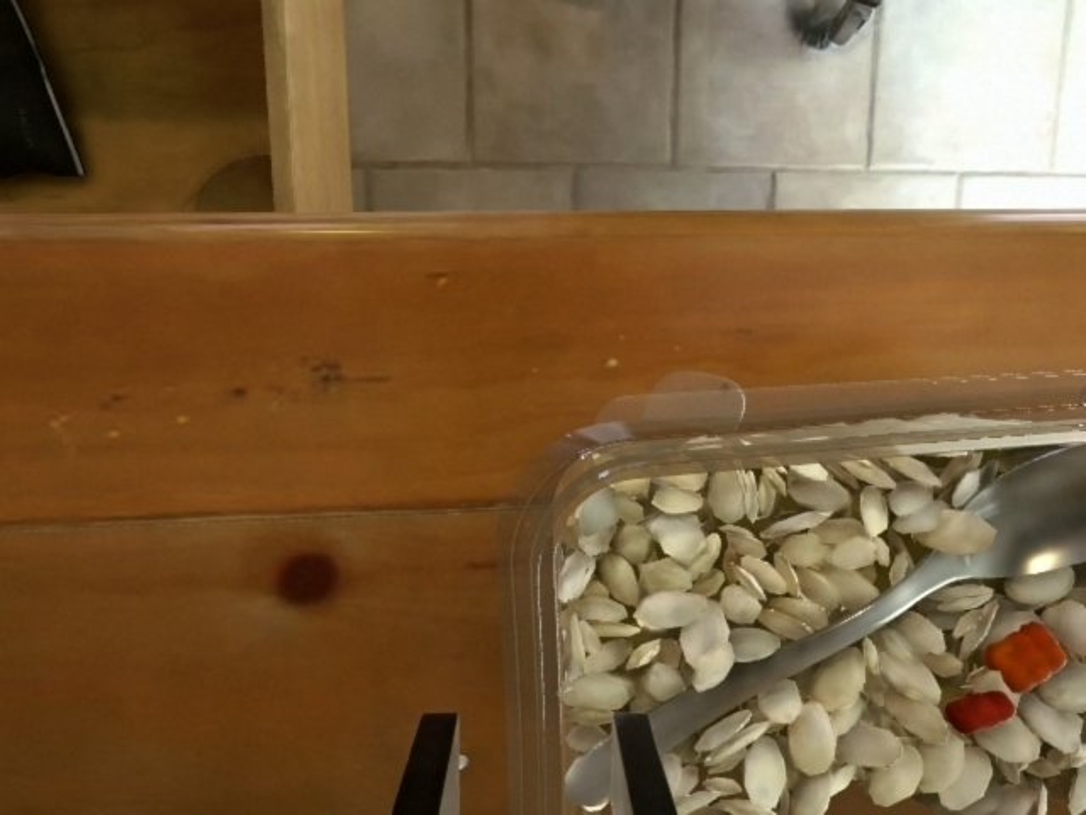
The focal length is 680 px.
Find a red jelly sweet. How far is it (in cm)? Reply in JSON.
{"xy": [991, 712], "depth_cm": 17.5}
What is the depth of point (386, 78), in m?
0.988
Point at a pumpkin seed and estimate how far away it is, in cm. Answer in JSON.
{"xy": [755, 639], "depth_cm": 18.1}
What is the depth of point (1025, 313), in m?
0.209
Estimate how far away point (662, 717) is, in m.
0.182
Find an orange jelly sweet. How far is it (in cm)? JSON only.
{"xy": [1039, 647], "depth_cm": 17.5}
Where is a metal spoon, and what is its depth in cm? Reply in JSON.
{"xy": [1039, 506], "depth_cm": 17.7}
